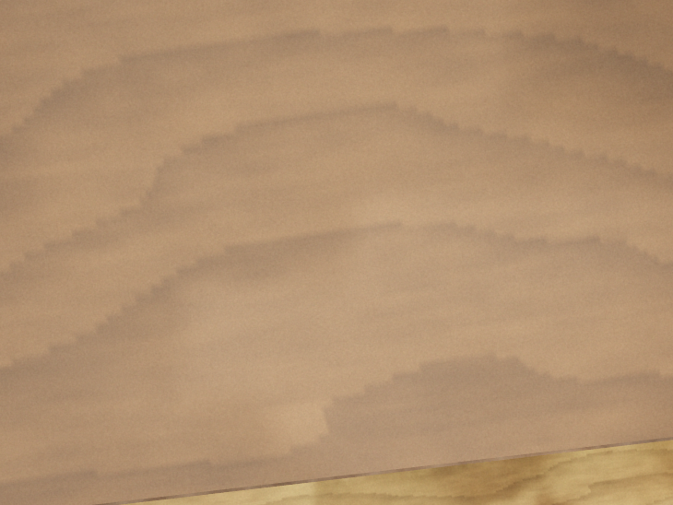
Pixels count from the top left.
- depth from camera for point (260, 502)
Tell me briefly.
- The depth is 0.170 meters.
- Give me the range from the camera to point (595, 201). Tell me briefly.
- Its depth is about 0.047 meters.
- Point (236, 34): more than 0.09 meters from the lens or not? Answer yes or no.
- no
